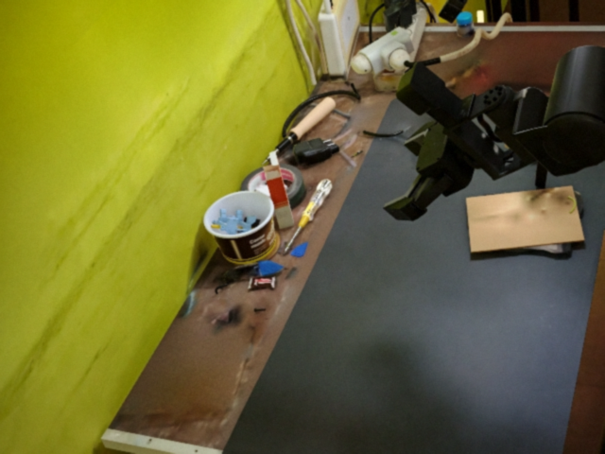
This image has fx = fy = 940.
* **the small orange white box located at <284, 203> camera depth (feet):** 4.9
* **greater camera distance (the spot at pixel <521, 342>, the soldering iron located at <310, 120>):** soldering iron located at <310, 120>
* **distance from camera to the spot at pixel <322, 364> (feet):** 4.2
* **depth margin the tan card located at <545, 213> over the spot at pixel <514, 381> (feet):** 0.7
